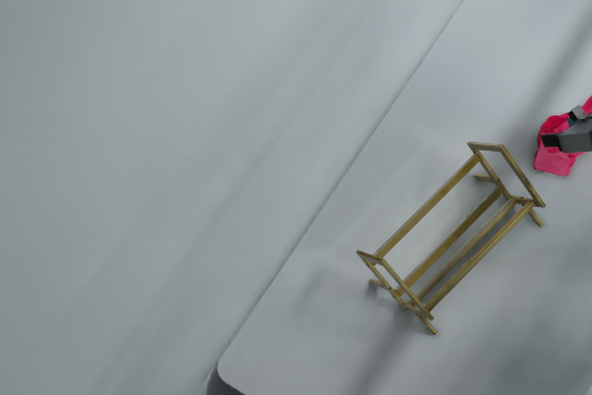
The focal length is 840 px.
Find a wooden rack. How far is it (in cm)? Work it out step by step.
Pixel: (492, 242)
Opposite edges: (392, 297), (520, 169)
Size in the image = sqrt((520 - 392)^2 + (297 - 169)^2) = 181 px
Real size ≈ 42.7 cm
Depth = focal length * real size / size in the image = 840 * 42.7 / 181 = 198.2 cm
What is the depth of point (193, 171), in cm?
159.6
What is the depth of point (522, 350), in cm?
200.3
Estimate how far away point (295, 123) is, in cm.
186.8
